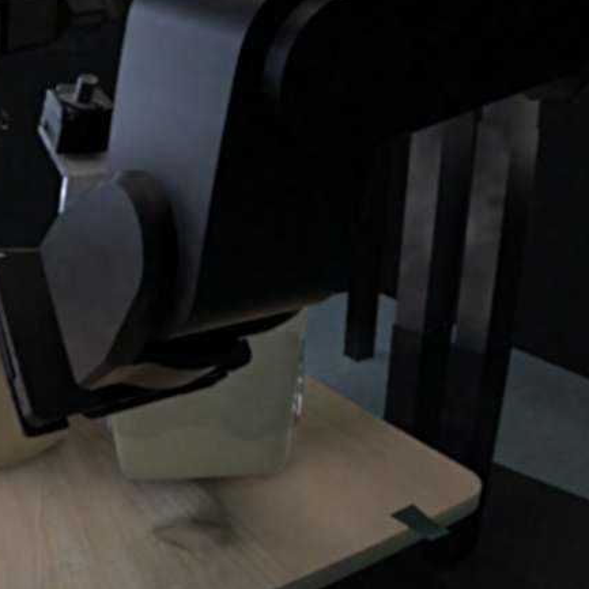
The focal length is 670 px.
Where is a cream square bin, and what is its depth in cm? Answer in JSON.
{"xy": [219, 460], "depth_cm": 49.7}
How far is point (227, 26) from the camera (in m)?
0.141
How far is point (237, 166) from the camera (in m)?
0.156
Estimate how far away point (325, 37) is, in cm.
14.3
